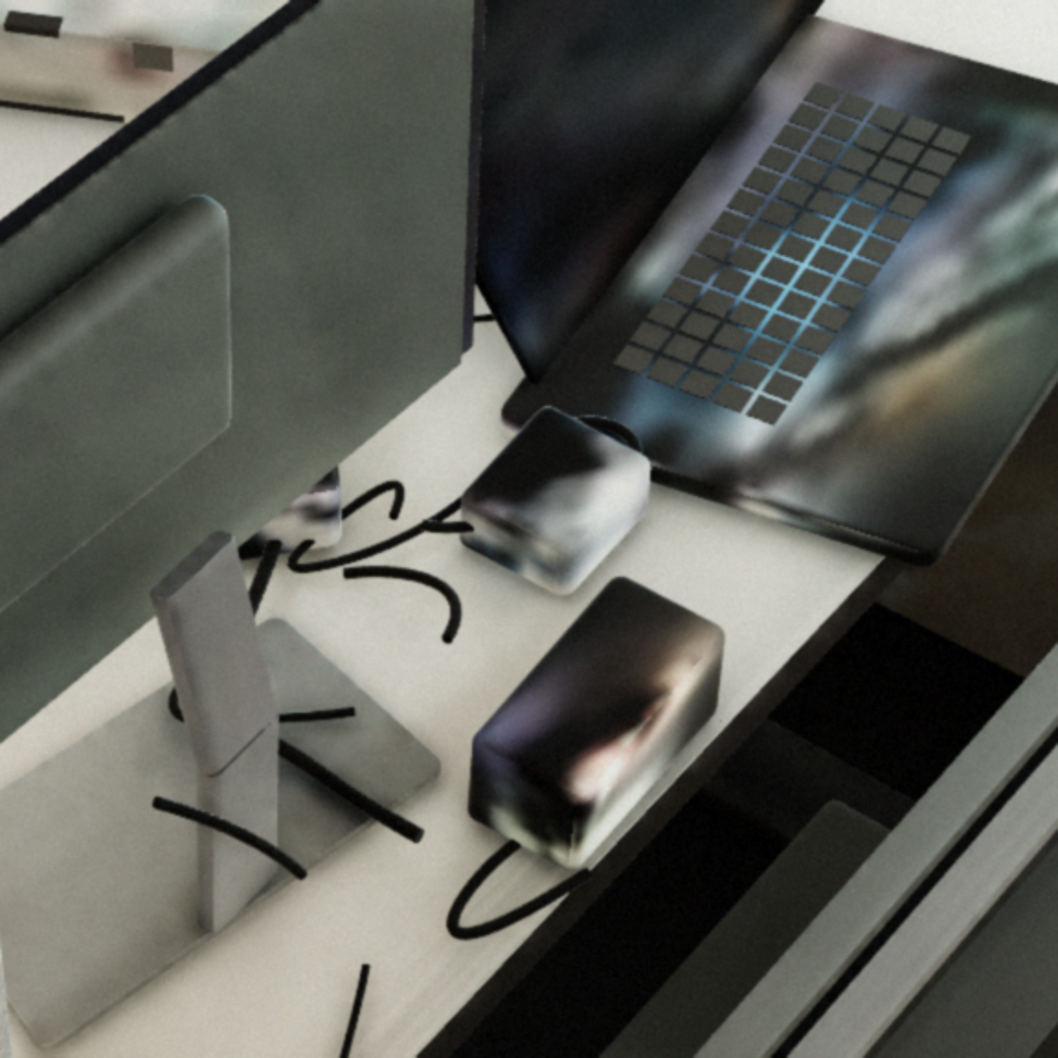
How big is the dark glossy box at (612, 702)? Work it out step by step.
Actual span ≈ 14.2 cm
Opposite edges: (499, 833), (693, 611)
Apparent span = √((693 - 499)² + (833 - 611)²) = 295 px
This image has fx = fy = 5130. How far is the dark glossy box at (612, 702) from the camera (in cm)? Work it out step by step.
Distance from the camera = focal length · actual span / apparent span = 5130 · 14.2 / 295 = 246.9 cm
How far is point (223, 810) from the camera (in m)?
2.35
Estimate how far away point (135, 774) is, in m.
2.48
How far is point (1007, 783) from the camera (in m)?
2.67
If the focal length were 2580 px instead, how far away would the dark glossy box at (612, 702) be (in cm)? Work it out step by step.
Distance from the camera = focal length · actual span / apparent span = 2580 · 14.2 / 295 = 124.2 cm
